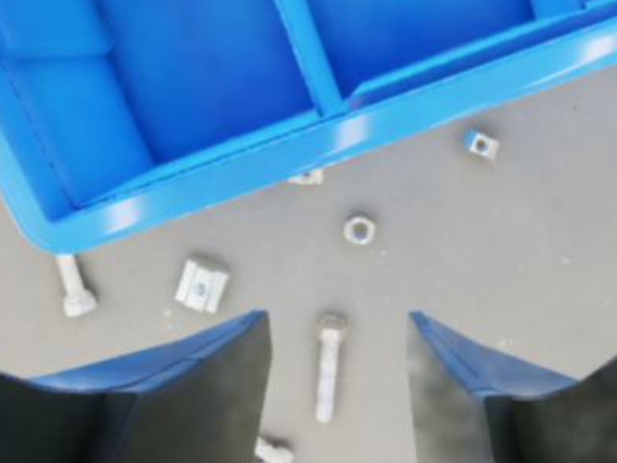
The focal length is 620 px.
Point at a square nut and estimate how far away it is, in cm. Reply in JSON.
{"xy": [211, 289], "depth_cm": 26.6}
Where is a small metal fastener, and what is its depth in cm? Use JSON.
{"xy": [493, 145], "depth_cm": 24.7}
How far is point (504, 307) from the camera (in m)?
0.270
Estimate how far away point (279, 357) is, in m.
0.281
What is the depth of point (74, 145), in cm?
20.3
